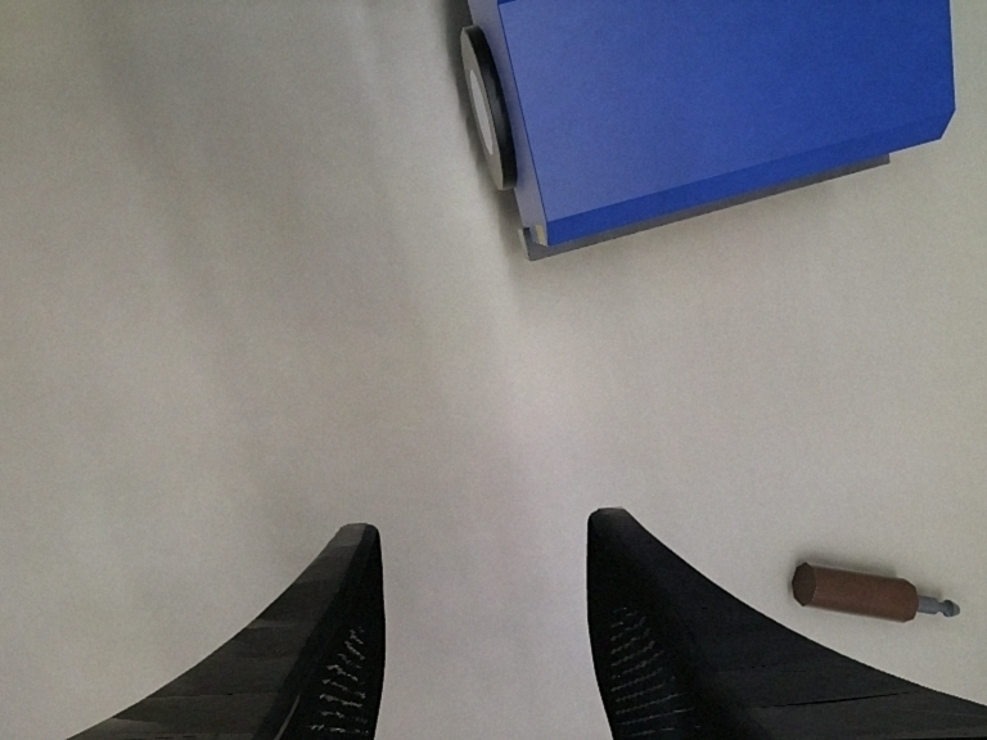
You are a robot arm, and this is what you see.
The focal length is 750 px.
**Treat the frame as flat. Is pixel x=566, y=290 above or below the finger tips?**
Above

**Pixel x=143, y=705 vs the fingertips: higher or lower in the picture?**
Lower

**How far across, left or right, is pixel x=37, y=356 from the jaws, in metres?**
Left: 0.130 m

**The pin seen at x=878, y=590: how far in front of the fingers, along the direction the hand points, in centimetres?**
10.6 cm

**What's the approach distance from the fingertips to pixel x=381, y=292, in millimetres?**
122 mm

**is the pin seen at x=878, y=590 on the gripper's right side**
Yes

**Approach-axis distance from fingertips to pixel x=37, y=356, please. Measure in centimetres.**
11.5 cm

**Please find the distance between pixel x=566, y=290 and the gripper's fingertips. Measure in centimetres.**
12.9 cm

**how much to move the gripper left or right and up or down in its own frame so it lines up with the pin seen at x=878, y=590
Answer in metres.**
Right: 0.137 m, then down: 0.082 m

